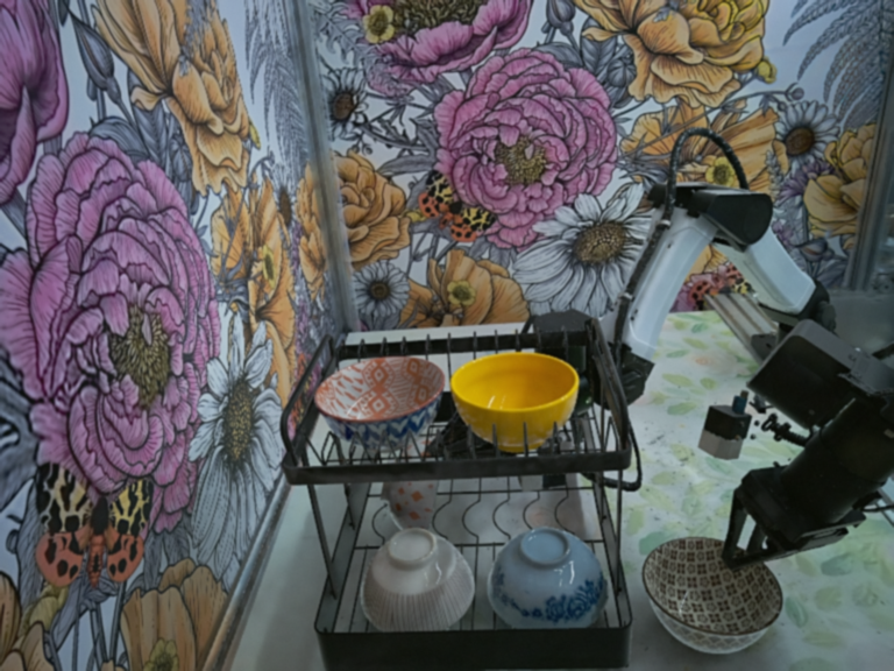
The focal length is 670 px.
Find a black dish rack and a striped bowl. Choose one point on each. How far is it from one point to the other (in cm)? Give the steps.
Black dish rack: pixel (546, 651), depth ≈ 57.7 cm
Striped bowl: pixel (421, 574), depth ≈ 62.9 cm
Gap in the image plane ≈ 11.9 cm
Depth gap = 62.9 − 57.7 = 5.2 cm
Total distance = √(gap in the image plane² + depth gap²) = √(11.9² + 5.2²) = 13.0 cm
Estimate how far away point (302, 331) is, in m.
1.11
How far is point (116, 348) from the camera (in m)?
0.56
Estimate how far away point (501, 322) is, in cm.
138.6
